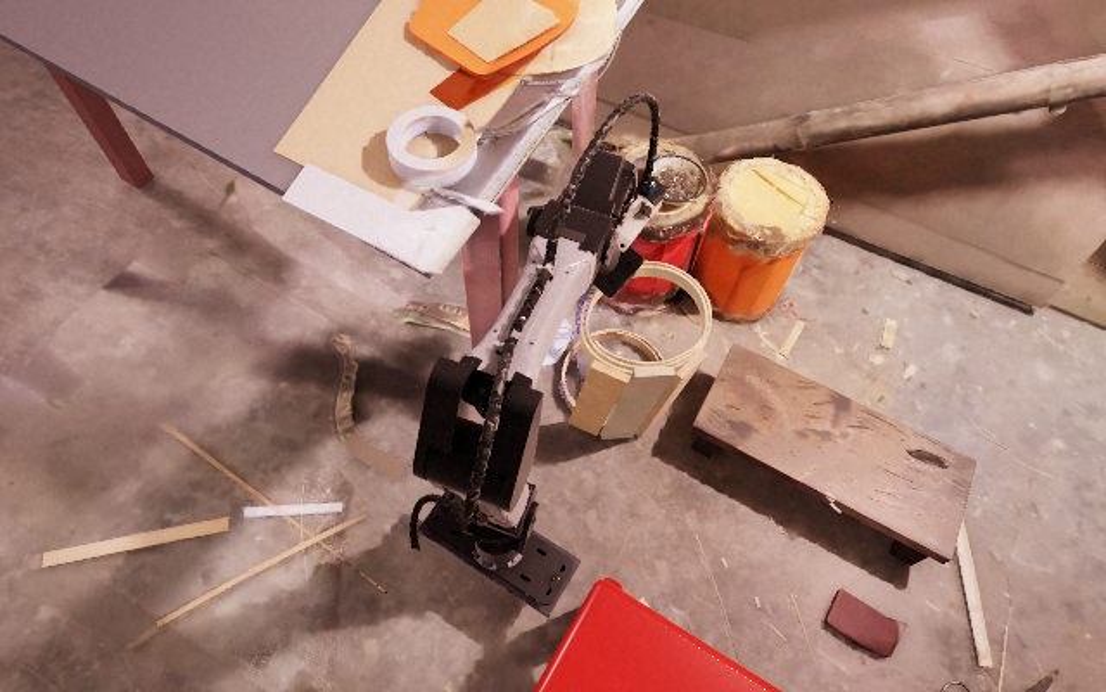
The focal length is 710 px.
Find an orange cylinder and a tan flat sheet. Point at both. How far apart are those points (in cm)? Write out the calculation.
Orange cylinder: pixel (737, 289), depth ≈ 120.4 cm
Tan flat sheet: pixel (349, 139), depth ≈ 72.2 cm
Difference in the image plane ≈ 53.2 cm
Depth difference = 120.4 - 72.2 = 48.2 cm
Total distance = sqrt(difference in the image plane^2 + depth difference^2) = sqrt(53.2^2 + 48.2^2) = 71.8 cm
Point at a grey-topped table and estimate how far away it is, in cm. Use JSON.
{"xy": [201, 73], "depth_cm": 76.5}
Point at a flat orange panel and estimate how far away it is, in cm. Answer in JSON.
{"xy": [427, 32], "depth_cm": 79.4}
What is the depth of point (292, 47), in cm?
79.3
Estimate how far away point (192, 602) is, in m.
1.002
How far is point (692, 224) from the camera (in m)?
1.083
